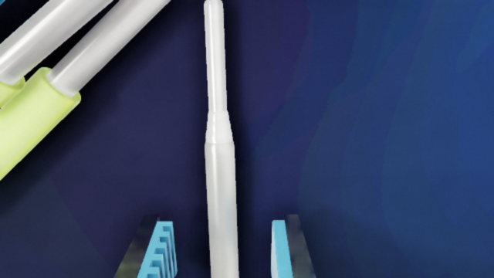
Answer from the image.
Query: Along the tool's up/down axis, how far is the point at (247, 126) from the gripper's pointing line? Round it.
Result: 1 inch up
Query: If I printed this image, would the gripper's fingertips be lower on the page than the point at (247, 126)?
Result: Yes
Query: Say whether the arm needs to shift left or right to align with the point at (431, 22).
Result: Right
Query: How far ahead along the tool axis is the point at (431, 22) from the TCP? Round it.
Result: 1 inch
